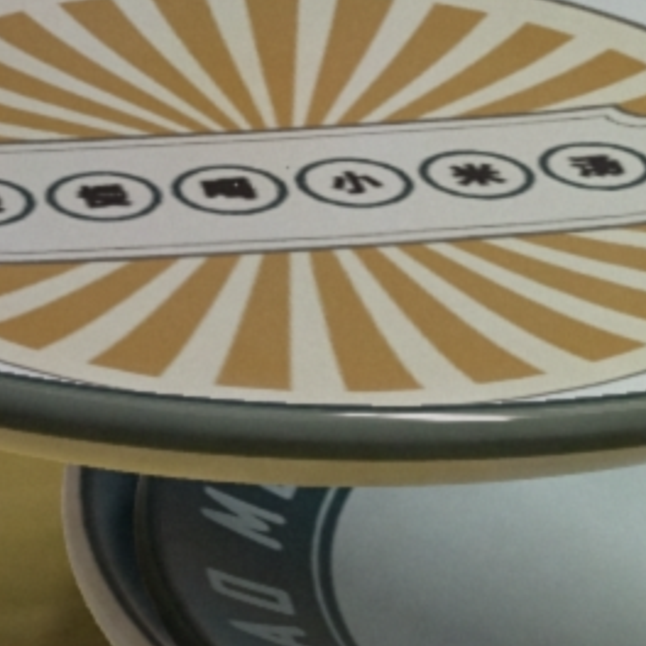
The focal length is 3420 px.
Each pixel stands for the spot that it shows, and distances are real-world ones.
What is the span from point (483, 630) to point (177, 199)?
124 millimetres

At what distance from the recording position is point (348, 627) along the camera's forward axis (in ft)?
1.519

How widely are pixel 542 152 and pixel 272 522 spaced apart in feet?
0.381

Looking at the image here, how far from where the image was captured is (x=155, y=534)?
1.517 ft

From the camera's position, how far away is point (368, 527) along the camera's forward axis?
48.9 cm

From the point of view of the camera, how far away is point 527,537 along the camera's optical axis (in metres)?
0.491

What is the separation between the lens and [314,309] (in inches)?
13.49

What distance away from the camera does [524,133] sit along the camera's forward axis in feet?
1.263

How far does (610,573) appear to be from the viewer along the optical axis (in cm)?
48.2

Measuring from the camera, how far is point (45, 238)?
13.94 inches

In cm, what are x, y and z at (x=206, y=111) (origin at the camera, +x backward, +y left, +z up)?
(-38.6, 1.3, 2.4)

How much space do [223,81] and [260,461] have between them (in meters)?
0.118

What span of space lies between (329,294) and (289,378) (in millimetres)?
22

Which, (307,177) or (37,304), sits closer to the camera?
(37,304)

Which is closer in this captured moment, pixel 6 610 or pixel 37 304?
pixel 37 304

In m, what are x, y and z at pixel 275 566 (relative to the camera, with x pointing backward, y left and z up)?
(-0.472, 0.007, -0.034)

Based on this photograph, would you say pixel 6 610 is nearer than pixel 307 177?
No
